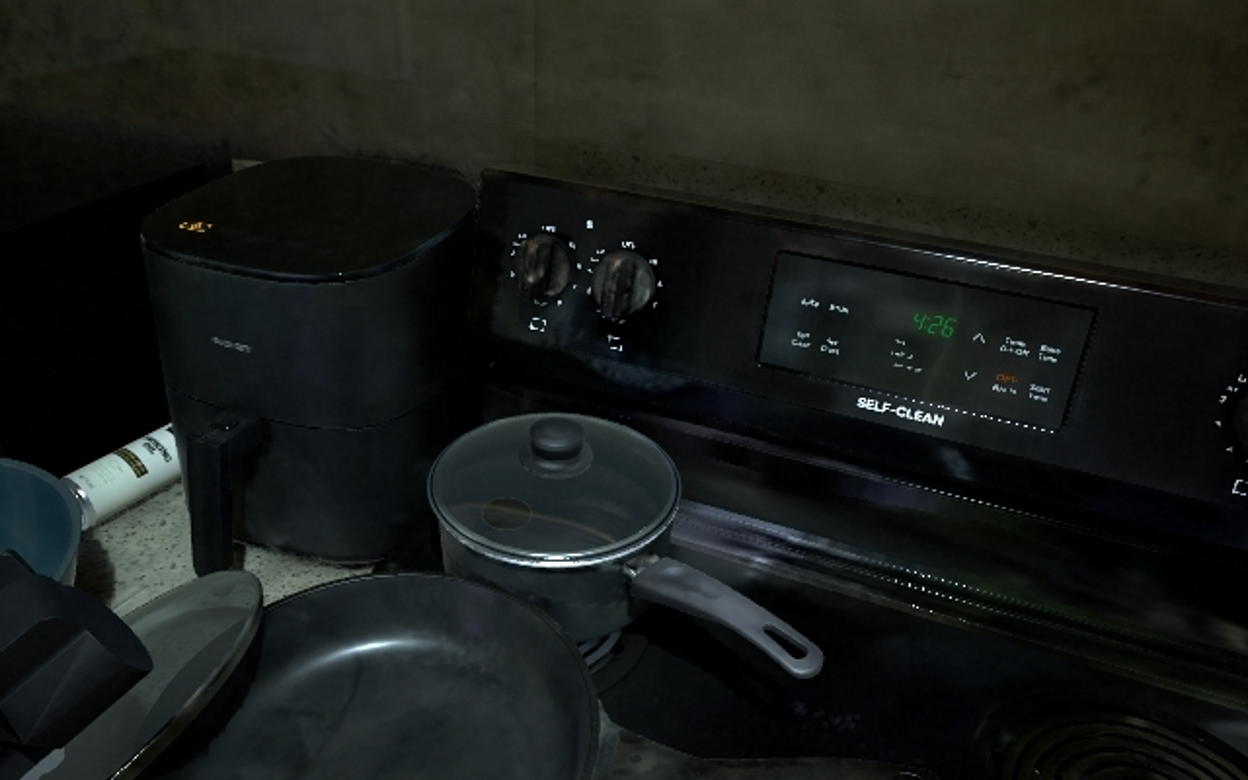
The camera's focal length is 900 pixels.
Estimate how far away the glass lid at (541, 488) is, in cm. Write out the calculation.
Physical size ≈ 19.4 cm
Opposite edges: (427, 488), (682, 488)
Size in the image = 682 − 427 = 255 px
Depth = focal length × physical size / size in the image = 900 × 19.4 / 255 = 68.5 cm
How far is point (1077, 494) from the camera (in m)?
0.668
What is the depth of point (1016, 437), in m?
0.662
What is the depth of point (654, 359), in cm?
74.7
